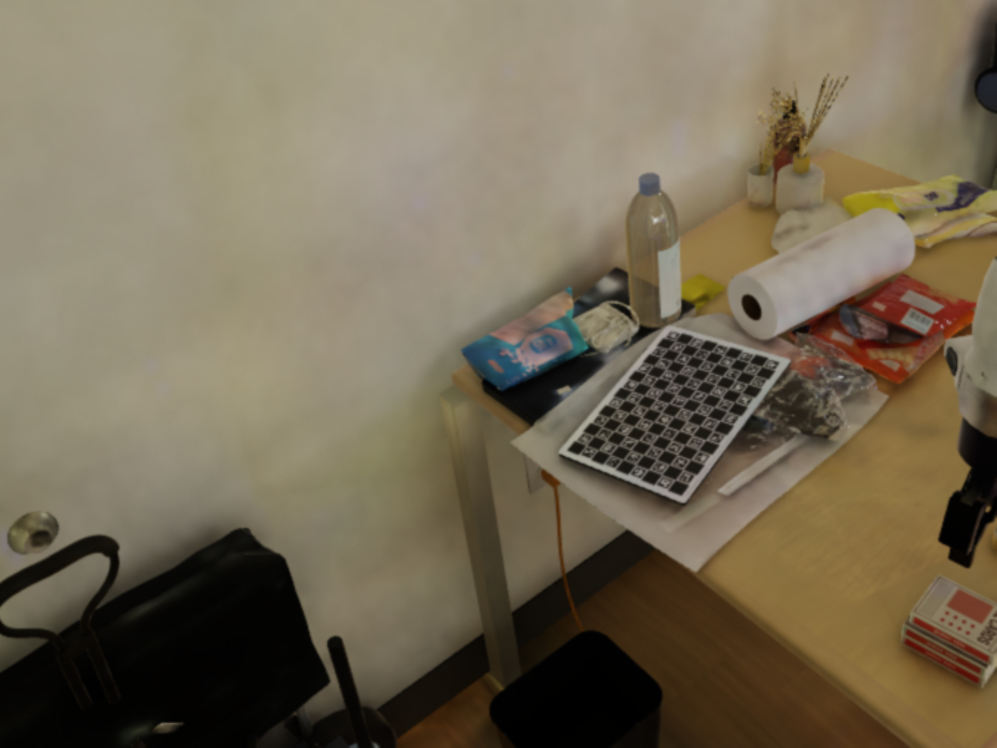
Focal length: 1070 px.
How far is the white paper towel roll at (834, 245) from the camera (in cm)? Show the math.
Real size ≈ 29.3 cm
Edges: (728, 301), (896, 214)
Apparent size = √((896 − 728)² + (301 − 214)²) = 189 px
Depth = focal length × real size ÷ apparent size = 1070 × 29.3 ÷ 189 = 165.9 cm
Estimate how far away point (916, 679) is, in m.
1.16
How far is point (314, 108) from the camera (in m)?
1.36
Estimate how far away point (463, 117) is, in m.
1.50
